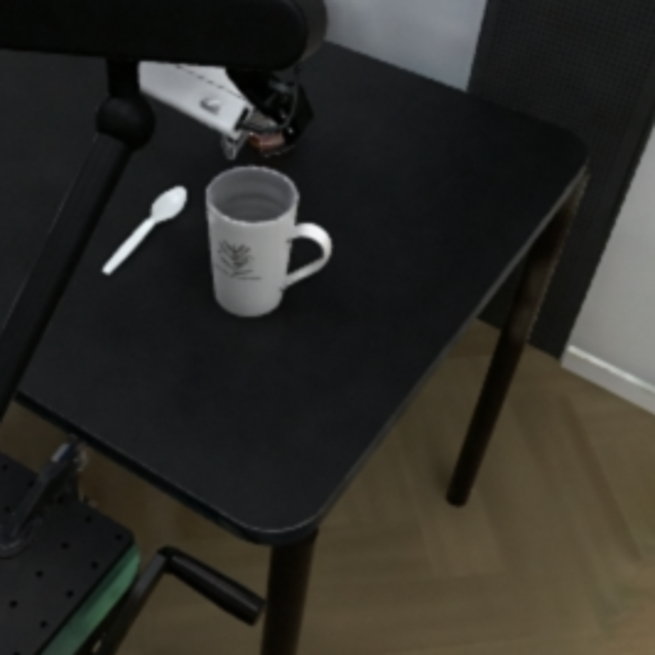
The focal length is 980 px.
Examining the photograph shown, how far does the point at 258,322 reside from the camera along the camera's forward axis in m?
0.97

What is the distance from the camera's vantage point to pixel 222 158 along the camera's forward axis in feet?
3.78

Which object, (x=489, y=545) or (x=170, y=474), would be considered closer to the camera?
(x=170, y=474)

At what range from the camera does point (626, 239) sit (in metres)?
1.76

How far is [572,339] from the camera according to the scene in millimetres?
1959

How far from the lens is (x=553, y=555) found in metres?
1.69

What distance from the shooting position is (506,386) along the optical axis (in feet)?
4.91

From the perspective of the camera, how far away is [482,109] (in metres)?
1.26

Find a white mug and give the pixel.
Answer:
(263, 253)

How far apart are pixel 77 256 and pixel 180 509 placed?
1.31m

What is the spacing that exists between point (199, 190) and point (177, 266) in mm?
128

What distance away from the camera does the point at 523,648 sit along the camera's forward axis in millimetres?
1565

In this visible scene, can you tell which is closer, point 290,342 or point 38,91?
point 290,342

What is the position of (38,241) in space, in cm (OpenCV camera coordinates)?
(-31.1, -9.2, 102.9)

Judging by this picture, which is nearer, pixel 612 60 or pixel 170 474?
pixel 170 474

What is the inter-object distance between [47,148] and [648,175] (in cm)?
99.8

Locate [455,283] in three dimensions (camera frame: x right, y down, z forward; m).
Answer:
(0.130, -0.045, 1.035)

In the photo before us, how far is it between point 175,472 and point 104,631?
0.16m
